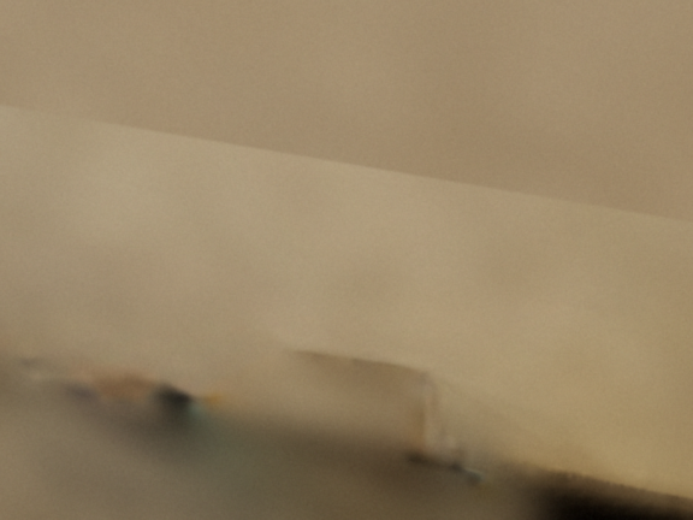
Operator: Depth of the surface at <223, 130> from the viewer?
A. 2.63 m B. 1.35 m C. 0.69 m
Robot: A
Operator: the surface at <670, 24> further than 1 m from cam
A. Yes B. No
Robot: A
Operator: What distance is the surface at <279, 12> from the camera at?
A. 2.49 m B. 1.40 m
Robot: A
Operator: does the surface at <7, 83> sit further than 5 m away from the lens
A. Yes B. No
Robot: B
